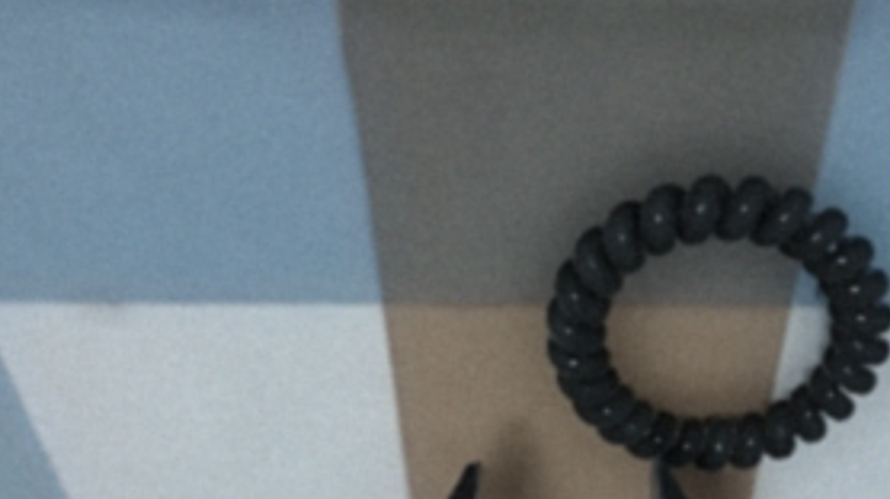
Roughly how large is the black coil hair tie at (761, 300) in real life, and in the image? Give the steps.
True size ≈ 5.0 cm
Edges: (567, 398), (873, 245)
Size in pixels = sqrt((873 - 567)^2 + (398 - 245)^2) = 342 px
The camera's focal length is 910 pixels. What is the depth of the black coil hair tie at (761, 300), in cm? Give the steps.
Distance = focal length * true size / size in pixels = 910 * 5.0 / 342 = 13.3 cm
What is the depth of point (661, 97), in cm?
12.2
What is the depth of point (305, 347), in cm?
14.9
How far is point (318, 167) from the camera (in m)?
0.129
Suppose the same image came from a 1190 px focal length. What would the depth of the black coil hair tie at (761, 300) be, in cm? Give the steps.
Distance = focal length * true size / size in pixels = 1190 * 5.0 / 342 = 17.4 cm
